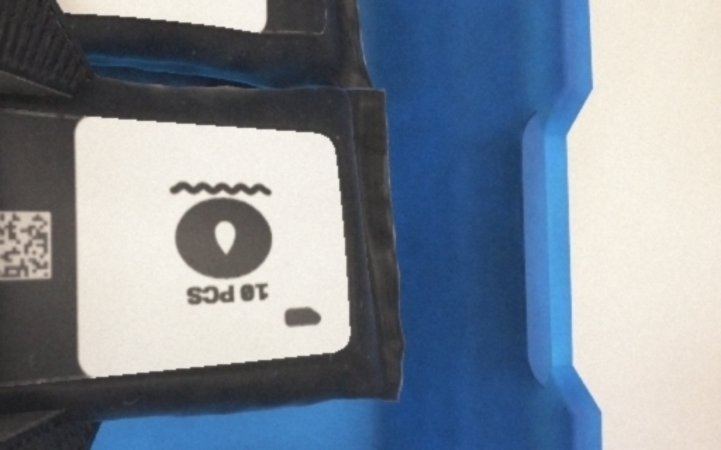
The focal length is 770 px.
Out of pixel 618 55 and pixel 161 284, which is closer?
pixel 161 284

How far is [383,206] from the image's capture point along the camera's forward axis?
8.46 inches

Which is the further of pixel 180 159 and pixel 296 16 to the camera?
pixel 296 16

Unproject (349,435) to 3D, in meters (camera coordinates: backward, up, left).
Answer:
(-0.261, -0.071, 0.004)

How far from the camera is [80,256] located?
157 millimetres

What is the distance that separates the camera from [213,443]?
0.238 m

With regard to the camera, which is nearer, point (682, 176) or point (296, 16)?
point (296, 16)

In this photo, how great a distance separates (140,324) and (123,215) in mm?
23

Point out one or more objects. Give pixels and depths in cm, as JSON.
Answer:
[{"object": "black package", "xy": [286, 229], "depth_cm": 18.2}]

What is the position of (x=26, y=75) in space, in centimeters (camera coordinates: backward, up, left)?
(-14.7, 2.9, 6.4)

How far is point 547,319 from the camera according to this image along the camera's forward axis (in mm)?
219

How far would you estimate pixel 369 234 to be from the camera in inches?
8.46

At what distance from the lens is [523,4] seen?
224 mm

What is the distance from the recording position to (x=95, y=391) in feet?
0.524

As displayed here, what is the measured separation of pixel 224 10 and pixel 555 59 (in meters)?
0.092

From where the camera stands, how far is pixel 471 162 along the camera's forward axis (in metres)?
0.238

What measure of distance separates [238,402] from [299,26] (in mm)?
109

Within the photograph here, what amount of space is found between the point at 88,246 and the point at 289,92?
69 mm
